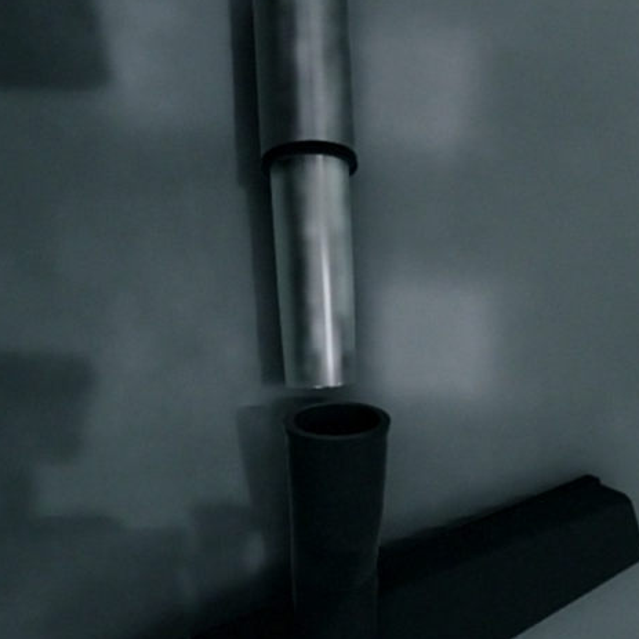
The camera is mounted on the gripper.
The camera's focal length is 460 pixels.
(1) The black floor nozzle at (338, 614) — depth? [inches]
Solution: The black floor nozzle at (338, 614) sits about 6.6 in away.
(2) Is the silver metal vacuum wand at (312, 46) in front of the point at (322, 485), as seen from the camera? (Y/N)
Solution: N
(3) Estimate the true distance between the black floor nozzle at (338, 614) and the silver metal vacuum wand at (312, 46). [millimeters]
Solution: The distance is about 215 mm.
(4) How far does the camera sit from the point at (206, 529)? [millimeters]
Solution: The camera is 200 mm from the point at (206, 529).
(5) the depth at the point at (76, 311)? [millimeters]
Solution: I'd estimate 198 mm.
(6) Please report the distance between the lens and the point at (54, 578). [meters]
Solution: Around 0.190 m.
